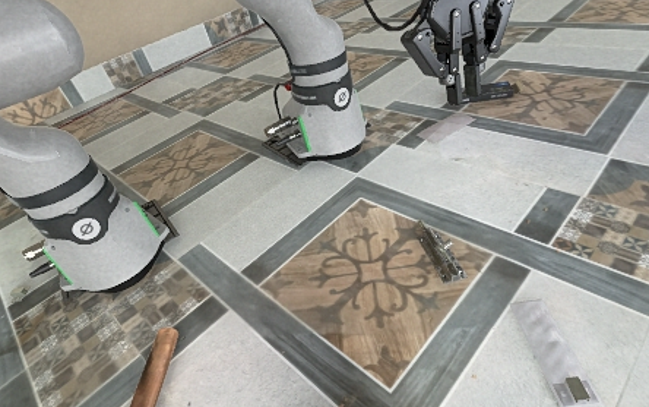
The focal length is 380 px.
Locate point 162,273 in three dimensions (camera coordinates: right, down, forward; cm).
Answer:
(-27.5, 12.0, 63.4)

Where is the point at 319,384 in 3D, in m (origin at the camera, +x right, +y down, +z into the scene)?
(-0.006, 0.212, 0.435)

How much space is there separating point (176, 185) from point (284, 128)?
0.281m

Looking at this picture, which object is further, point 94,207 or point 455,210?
point 455,210

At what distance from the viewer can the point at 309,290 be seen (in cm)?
54.5

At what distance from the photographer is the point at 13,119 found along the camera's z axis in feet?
4.415

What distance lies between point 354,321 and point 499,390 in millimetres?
180

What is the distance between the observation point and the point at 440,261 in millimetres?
532

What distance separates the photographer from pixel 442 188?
2.179 ft

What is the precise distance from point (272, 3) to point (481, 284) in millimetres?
514

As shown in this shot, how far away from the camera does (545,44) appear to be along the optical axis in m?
1.045

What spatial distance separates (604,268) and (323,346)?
37.2 centimetres

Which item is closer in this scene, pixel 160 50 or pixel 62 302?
pixel 62 302

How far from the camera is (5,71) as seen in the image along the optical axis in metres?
0.423

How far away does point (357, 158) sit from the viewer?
789 millimetres

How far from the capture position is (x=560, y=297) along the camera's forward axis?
1.513 ft

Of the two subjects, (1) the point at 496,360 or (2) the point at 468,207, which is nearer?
(1) the point at 496,360

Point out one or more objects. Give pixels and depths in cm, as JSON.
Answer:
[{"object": "metal tower bolt", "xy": [436, 245], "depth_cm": 54.8}, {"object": "translucent plastic packet", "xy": [535, 325], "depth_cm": 42.6}]
